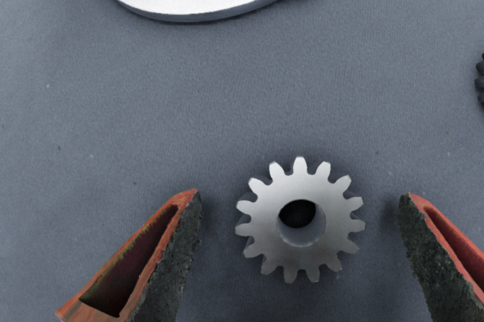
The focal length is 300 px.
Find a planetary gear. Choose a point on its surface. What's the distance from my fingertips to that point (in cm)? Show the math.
Where the fingertips would meet: pixel (300, 217), depth ≈ 9.7 cm
Planetary gear: pixel (294, 185), depth ≈ 9.1 cm
Ahead = object depth − fingertip depth = 9.1 − 9.7 = -0.6 cm
Right of the fingertips ≈ -0.3 cm
Down from the fingertips ≈ -1.2 cm
Straight-line distance = √(ahead² + right² + down²) = √((-0.6)² + (-0.3)² + (-1.2)²) = 1.4 cm
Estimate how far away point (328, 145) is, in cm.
11.8
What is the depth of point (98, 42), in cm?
12.1
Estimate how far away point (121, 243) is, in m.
0.111
